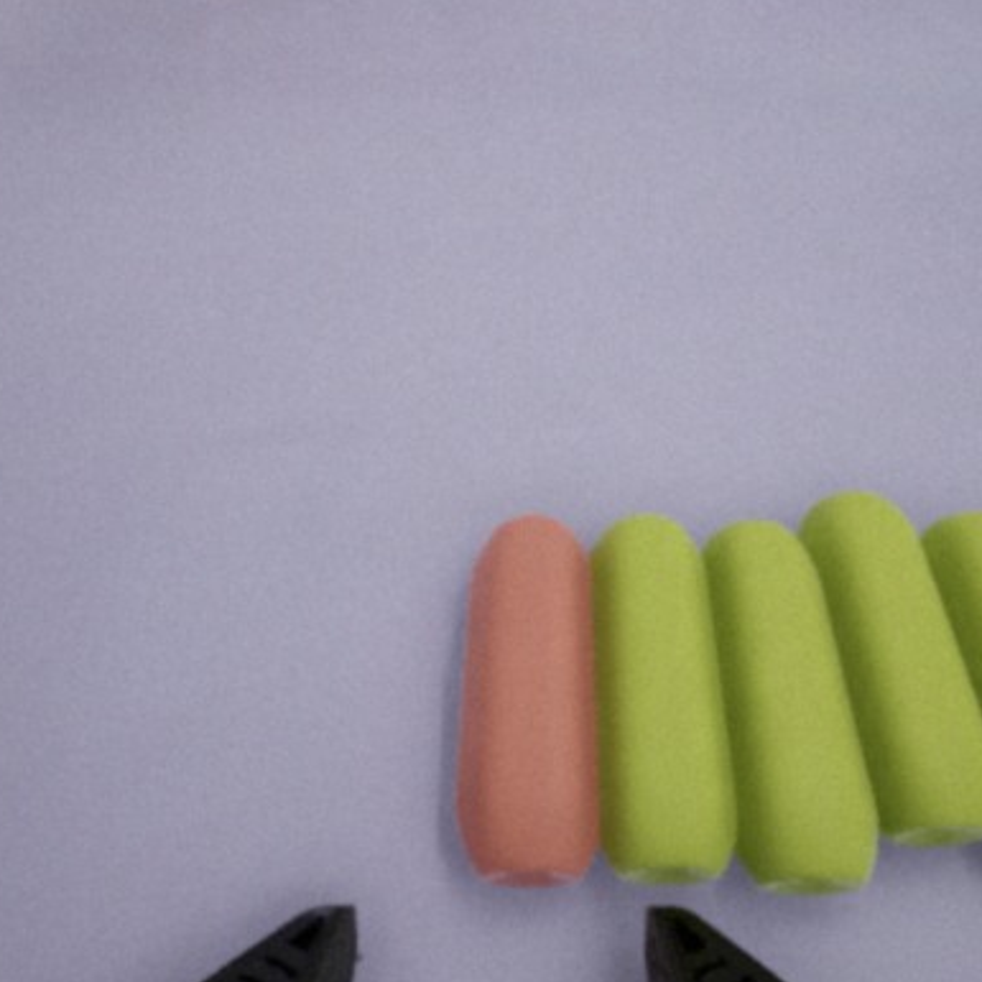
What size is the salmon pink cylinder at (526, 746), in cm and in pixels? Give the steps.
Physical size: about 5.2 cm
Edge pixels: (526, 515), (526, 886)
Size in the image = 886 - 515 = 371 px
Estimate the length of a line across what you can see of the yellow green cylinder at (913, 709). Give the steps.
Physical size: about 5.2 cm
Edge pixels: (852, 490), (951, 843)
Size in the image = sqrt((951 - 852)^2 + (843 - 490)^2) = 367 px
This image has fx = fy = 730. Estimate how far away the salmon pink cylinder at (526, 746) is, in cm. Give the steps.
Depth = focal length * physical size / size in the image = 730 * 5.2 / 371 = 10.2 cm
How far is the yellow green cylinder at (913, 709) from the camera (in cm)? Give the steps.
Depth = focal length * physical size / size in the image = 730 * 5.2 / 367 = 10.3 cm
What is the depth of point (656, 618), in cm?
10.6
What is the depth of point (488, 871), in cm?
9.1
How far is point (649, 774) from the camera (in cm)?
9.3
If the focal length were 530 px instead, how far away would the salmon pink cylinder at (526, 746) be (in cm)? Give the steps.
Depth = focal length * physical size / size in the image = 530 * 5.2 / 371 = 7.4 cm
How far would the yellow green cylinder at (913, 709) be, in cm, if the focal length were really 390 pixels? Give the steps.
Depth = focal length * physical size / size in the image = 390 * 5.2 / 367 = 5.5 cm
